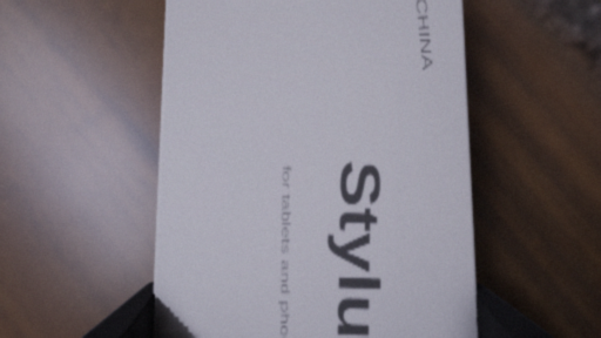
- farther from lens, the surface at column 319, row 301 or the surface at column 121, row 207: the surface at column 121, row 207
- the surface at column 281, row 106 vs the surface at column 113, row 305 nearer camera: the surface at column 281, row 106
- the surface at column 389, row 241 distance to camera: 9.2 cm
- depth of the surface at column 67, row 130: 14.9 cm
